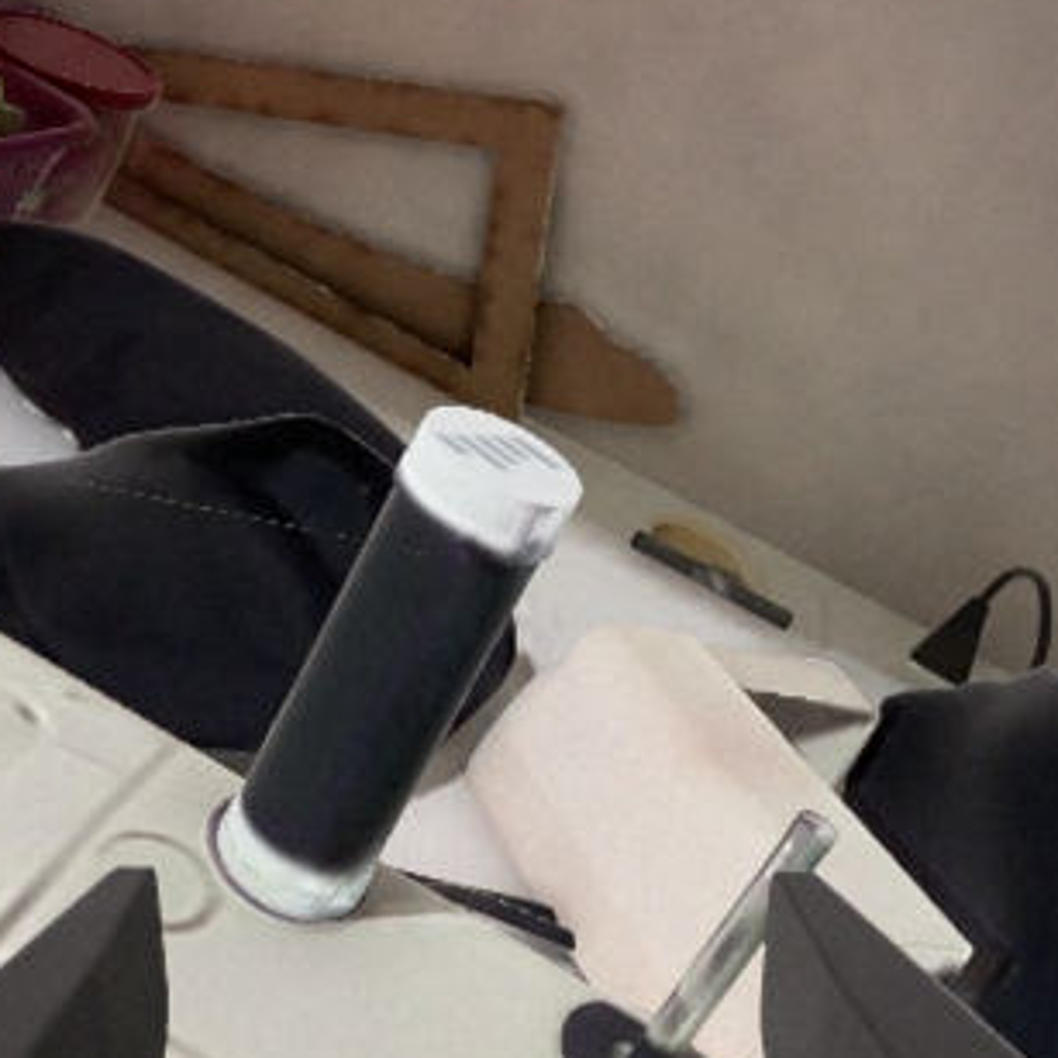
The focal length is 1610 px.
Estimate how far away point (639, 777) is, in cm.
50.6
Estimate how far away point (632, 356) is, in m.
0.848
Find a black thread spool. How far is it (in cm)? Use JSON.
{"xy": [291, 797], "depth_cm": 17.3}
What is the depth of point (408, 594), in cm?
16.2
